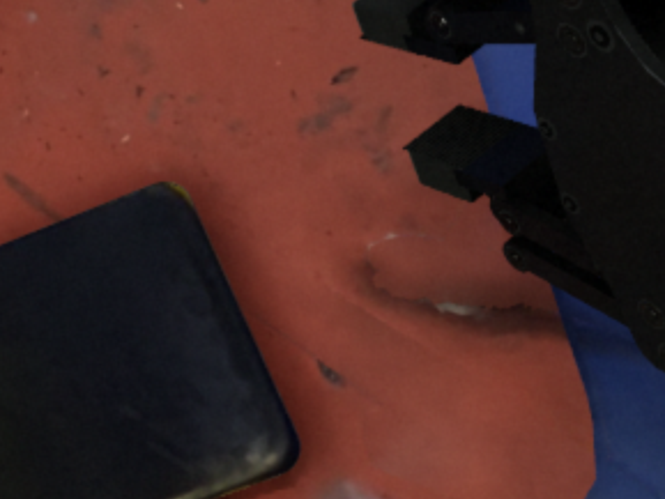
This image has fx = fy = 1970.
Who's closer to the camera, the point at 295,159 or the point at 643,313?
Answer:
The point at 643,313
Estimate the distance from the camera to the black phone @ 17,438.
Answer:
50.0 centimetres
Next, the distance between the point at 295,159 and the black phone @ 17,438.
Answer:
10.0 centimetres
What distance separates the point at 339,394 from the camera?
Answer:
50.9 centimetres
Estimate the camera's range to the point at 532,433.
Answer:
50.5 centimetres
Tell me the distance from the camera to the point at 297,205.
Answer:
50.9 centimetres
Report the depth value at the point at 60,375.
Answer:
49.9 centimetres
